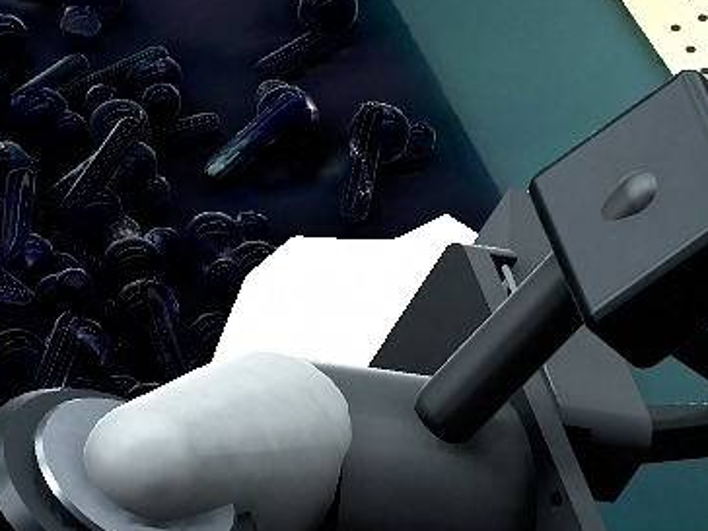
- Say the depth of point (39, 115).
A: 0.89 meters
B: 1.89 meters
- B
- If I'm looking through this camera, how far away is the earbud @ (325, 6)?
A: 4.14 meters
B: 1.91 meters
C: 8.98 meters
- B
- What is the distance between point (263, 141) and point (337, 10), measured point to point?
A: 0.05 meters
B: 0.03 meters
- A
